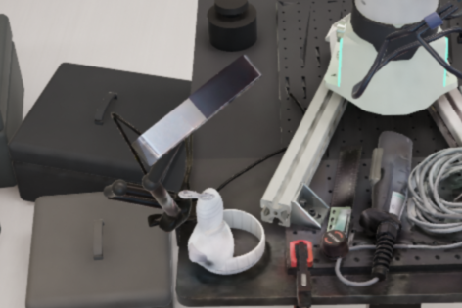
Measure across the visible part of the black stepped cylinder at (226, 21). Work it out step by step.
Physical span ≈ 7.8 cm
Endpoints: (207, 21), (257, 21)
Apparent span = 257 - 207 = 50 px
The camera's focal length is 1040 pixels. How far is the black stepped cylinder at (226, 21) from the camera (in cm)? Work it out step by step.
Distance = focal length · physical span / apparent span = 1040 · 7.8 / 50 = 162.2 cm
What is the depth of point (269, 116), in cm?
153.7
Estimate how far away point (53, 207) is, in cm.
229.3
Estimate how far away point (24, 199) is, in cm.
251.1
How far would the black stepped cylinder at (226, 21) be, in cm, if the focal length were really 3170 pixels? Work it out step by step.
Distance = focal length · physical span / apparent span = 3170 · 7.8 / 50 = 494.5 cm
